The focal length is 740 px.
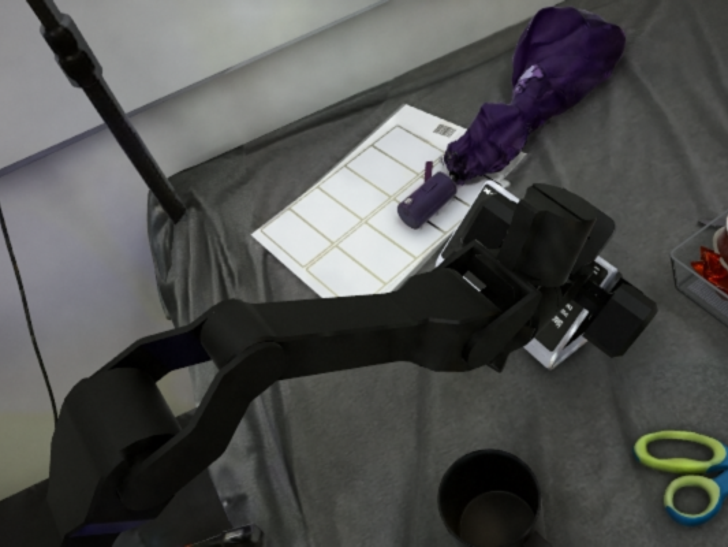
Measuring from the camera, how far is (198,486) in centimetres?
78.2

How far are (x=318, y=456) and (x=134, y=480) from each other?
385 mm

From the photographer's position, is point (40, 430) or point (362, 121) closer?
point (362, 121)

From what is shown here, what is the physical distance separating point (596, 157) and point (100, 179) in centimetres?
70.1

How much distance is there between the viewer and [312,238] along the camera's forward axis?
38.02 inches

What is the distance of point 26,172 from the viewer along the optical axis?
3.436 ft

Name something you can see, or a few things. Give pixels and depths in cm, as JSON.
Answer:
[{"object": "purple umbrella", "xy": [562, 63], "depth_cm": 97.0}]

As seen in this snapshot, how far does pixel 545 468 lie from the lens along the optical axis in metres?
0.699

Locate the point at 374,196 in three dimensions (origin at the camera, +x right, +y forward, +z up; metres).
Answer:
(0.015, 0.986, 0.103)

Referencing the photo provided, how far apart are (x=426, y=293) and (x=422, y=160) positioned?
0.498 metres

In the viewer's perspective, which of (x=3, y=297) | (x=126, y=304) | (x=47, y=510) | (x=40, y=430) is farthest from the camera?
(x=40, y=430)

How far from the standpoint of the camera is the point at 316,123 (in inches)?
44.23

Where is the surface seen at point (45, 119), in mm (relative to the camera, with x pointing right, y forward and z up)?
(-426, 1002, 206)

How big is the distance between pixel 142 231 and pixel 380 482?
0.640 meters

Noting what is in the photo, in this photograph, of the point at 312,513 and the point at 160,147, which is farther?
the point at 160,147

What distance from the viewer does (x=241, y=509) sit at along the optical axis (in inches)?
29.22

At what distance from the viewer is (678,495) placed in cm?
65.4

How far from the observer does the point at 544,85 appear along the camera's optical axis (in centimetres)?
96.6
